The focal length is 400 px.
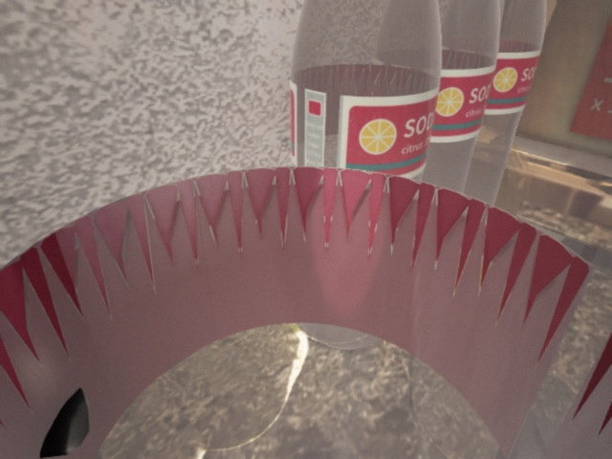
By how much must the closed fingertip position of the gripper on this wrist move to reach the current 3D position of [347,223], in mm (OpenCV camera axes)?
(11, -48, -7)

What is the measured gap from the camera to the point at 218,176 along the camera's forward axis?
0.283 ft

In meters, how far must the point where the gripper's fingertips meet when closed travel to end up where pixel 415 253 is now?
0.049

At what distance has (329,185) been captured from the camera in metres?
0.092

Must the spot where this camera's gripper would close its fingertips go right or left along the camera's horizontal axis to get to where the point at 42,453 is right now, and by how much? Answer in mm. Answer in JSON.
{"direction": "left", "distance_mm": 41}

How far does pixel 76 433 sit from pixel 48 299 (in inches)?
0.88

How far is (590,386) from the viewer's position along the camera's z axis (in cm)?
5.6

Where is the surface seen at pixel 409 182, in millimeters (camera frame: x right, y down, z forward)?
(22, -10, 84)

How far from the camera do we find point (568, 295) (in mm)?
61

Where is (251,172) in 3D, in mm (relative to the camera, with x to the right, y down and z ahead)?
(-12, -13, 89)

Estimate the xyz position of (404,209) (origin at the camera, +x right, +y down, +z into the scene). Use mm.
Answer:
(22, -4, 88)

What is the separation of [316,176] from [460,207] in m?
0.032

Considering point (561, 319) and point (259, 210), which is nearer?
point (561, 319)

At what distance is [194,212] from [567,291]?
71 millimetres

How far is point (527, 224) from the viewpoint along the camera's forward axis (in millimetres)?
68

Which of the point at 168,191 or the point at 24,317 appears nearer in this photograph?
the point at 24,317

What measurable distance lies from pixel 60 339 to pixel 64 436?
0.015 m

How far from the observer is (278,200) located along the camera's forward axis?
0.307 ft

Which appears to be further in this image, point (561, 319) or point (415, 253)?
point (415, 253)

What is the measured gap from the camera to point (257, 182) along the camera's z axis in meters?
0.090

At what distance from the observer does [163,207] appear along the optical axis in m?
0.082

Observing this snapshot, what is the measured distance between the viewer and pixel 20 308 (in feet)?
0.192
